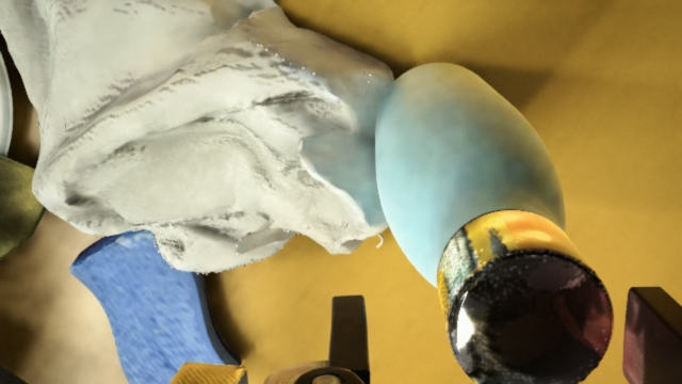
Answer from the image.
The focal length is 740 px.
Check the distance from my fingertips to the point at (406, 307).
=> 0.283m
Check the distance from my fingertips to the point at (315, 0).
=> 0.274m
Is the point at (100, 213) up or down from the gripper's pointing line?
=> down
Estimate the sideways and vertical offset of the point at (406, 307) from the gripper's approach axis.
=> 0.003m right, 0.107m down
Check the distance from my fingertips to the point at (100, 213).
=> 0.287m
